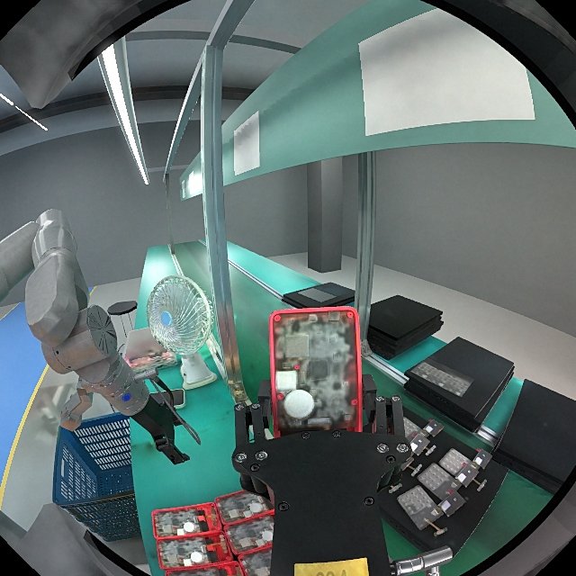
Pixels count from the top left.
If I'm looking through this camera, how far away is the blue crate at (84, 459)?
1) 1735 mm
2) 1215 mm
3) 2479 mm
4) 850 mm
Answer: 4)
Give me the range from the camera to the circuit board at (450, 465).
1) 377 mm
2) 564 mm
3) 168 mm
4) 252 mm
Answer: 1)
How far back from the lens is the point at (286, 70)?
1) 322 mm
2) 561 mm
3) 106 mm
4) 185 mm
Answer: 2)
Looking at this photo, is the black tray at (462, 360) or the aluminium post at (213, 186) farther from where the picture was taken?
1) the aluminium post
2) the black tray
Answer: 2)
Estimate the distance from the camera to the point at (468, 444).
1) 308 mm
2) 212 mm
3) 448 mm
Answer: 3)
